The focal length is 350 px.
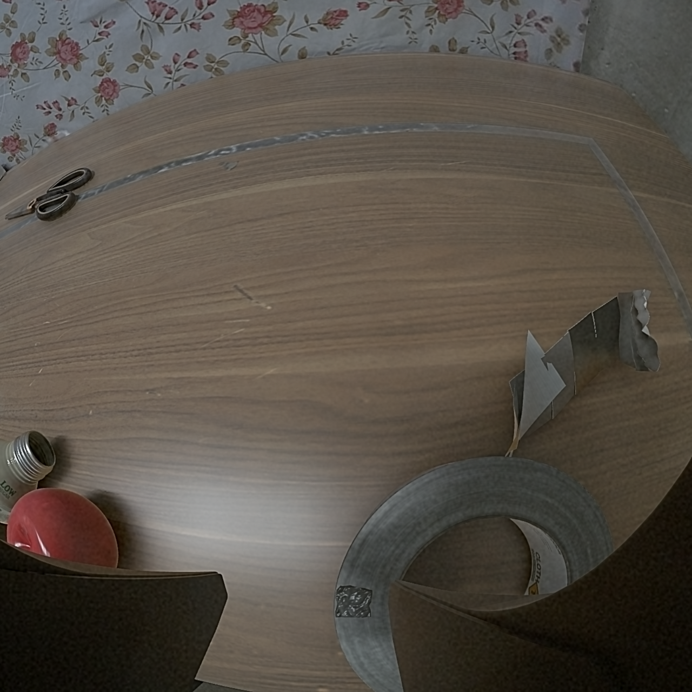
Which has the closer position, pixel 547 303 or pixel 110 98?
pixel 547 303

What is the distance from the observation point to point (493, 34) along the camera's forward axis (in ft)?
1.283

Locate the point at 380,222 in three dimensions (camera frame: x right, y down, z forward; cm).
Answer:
(2.7, -9.7, 26.5)

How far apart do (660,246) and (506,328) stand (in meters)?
0.218

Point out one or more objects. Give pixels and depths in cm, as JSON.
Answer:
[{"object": "grey duct tape", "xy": [534, 490], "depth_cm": 12.8}]

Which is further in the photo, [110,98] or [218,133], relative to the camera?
[110,98]

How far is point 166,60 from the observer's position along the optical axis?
1.313ft

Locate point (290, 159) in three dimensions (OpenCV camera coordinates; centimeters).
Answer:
(-5.4, -18.3, 31.0)

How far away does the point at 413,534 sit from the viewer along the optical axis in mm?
130

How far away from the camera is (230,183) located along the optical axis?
30.5 centimetres

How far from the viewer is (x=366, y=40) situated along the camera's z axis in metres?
0.419

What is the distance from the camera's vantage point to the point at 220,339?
0.774 feet

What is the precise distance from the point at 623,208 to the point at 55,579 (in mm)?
430

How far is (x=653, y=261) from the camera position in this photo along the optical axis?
232mm

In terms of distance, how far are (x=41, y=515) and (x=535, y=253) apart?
0.382m

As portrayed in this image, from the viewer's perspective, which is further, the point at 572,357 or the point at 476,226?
the point at 476,226

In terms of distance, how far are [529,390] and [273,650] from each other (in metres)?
0.209

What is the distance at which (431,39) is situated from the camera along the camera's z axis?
0.414m
